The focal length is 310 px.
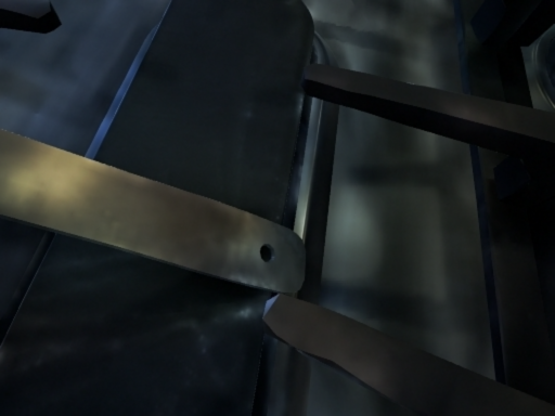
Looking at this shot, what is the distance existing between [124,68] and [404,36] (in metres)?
0.169

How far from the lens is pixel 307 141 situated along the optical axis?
14.5 centimetres

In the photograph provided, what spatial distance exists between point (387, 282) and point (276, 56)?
0.109 m

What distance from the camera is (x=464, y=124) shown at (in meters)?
0.072

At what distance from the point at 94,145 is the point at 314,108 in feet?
0.334

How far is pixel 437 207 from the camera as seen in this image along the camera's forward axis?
0.495ft

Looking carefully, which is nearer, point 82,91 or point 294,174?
point 294,174

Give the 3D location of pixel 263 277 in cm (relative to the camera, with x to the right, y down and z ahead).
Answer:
(-0.4, 2.1, 9.3)

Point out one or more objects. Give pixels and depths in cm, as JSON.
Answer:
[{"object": "long metal utensil", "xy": [149, 210], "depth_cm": 7.0}]

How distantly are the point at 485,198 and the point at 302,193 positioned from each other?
6.5 centimetres

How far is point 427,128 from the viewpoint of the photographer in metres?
0.076

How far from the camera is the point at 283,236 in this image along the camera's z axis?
0.338ft

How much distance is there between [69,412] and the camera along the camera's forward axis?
0.077m

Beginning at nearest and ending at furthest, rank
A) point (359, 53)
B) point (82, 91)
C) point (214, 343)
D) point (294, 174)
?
point (214, 343)
point (294, 174)
point (82, 91)
point (359, 53)

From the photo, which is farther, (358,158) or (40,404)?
(358,158)

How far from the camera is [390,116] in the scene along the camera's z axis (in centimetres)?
7.5

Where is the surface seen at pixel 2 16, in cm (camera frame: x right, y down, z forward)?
(-6.0, -4.2, 6.8)

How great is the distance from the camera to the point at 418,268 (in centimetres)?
13.7
